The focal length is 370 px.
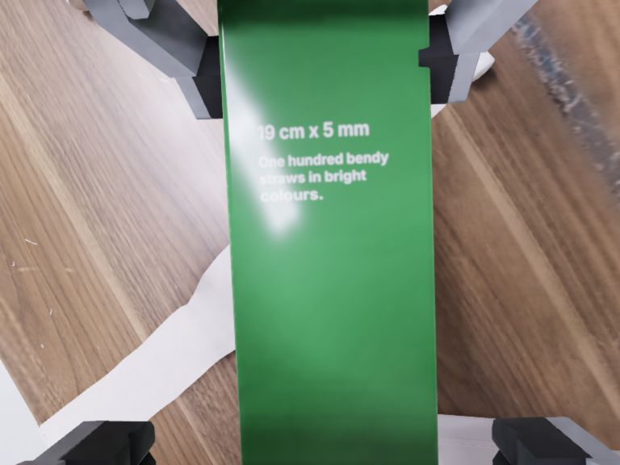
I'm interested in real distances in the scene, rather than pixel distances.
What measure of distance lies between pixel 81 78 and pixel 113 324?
190mm

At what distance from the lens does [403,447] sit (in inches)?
4.04

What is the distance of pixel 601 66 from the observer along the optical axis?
27.0 cm

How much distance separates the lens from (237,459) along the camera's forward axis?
286 mm

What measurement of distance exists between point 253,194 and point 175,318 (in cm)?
21.8

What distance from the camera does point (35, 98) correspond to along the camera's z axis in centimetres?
28.7

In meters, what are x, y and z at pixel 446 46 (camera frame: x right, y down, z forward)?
(0.034, -0.047, 0.094)

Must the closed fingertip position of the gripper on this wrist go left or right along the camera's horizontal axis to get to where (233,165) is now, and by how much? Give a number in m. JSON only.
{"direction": "left", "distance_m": 0.023}

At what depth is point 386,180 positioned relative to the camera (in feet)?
0.32

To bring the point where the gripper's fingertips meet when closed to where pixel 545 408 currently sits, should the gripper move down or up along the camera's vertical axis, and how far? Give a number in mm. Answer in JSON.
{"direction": "down", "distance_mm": 81}

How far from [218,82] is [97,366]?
27.4 centimetres

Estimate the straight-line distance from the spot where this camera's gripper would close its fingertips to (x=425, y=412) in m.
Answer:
0.03

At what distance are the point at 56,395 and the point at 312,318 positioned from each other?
0.959 feet

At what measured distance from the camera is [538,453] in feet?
0.22

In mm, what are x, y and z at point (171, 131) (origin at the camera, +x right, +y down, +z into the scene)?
(-105, -77, 283)

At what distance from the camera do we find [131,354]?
286 millimetres

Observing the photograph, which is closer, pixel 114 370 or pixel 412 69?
pixel 412 69

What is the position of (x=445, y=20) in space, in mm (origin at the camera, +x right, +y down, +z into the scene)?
(36, -56, 99)

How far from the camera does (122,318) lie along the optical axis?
0.29 meters

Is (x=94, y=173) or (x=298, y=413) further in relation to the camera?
(x=94, y=173)

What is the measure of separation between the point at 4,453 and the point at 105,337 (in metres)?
0.82

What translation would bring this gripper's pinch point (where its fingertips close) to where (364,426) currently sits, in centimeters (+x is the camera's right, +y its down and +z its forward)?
(1.2, 0.4, 1.7)

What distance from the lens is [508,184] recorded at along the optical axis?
0.27 m

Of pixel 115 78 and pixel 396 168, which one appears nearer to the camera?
pixel 396 168

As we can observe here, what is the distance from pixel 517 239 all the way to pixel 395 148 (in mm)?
222
